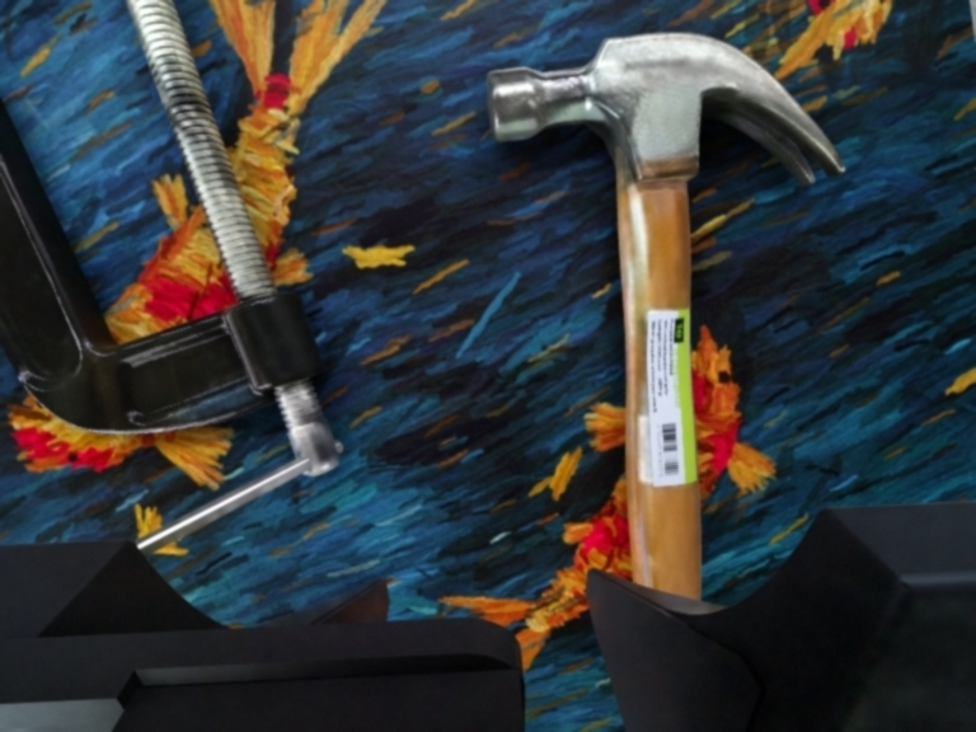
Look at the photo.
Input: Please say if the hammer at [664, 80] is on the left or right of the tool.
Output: Right
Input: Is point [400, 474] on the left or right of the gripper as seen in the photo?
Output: Left
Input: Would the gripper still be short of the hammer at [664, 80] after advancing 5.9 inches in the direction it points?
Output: No
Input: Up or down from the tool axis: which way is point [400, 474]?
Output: Down
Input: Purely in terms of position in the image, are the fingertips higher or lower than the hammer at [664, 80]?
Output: Lower
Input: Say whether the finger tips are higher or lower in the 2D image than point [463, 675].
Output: Higher
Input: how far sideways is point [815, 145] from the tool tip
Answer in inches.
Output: 5.0 inches right
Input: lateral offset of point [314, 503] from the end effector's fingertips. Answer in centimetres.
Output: 8.3 centimetres left
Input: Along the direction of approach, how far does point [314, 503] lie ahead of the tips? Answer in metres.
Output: 0.075 metres
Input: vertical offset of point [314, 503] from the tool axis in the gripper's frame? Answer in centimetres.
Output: 3.2 centimetres down
